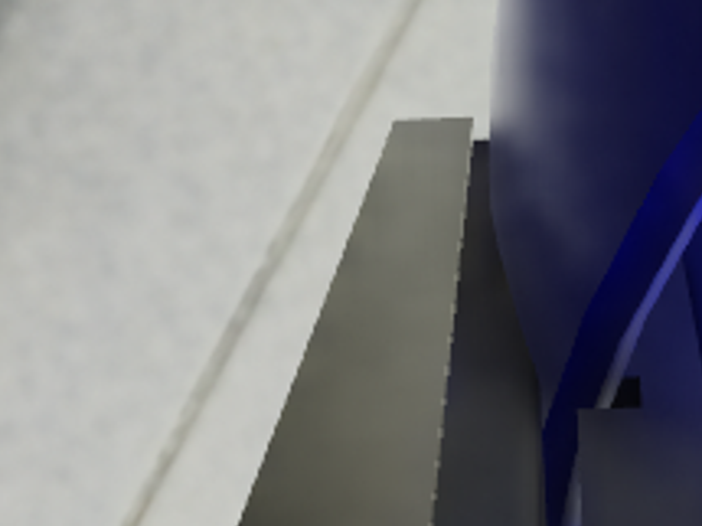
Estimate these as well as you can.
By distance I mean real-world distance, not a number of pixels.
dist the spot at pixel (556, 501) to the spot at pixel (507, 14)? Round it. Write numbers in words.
two centimetres

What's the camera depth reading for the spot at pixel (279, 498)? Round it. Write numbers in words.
five centimetres

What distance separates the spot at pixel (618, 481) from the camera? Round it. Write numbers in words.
five centimetres

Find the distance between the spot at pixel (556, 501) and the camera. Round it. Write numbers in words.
six centimetres

